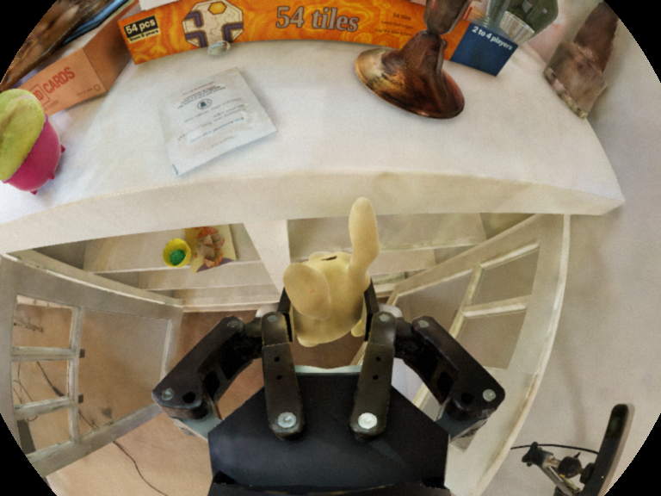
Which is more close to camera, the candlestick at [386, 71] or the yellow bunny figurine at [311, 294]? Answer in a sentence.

Comparing the candlestick at [386, 71] with the yellow bunny figurine at [311, 294], the nearer to the camera is the yellow bunny figurine.

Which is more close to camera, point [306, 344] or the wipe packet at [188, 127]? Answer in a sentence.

Comparing point [306, 344] with the wipe packet at [188, 127], the nearer to the camera is the wipe packet at [188, 127].

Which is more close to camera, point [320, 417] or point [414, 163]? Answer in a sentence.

Comparing point [320, 417] with point [414, 163], the nearer to the camera is point [320, 417].

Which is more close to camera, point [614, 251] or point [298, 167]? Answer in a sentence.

Comparing point [614, 251] with point [298, 167], the nearer to the camera is point [298, 167].

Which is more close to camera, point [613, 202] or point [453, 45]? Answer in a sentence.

Comparing point [613, 202] with point [453, 45], the nearer to the camera is point [453, 45].

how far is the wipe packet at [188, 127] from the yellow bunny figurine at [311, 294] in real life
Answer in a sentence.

The yellow bunny figurine at [311, 294] and the wipe packet at [188, 127] are 120 millimetres apart.

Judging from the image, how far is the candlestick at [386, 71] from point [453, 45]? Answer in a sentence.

The estimated distance from point [453, 45] to the candlestick at [386, 71] is 107 millimetres.

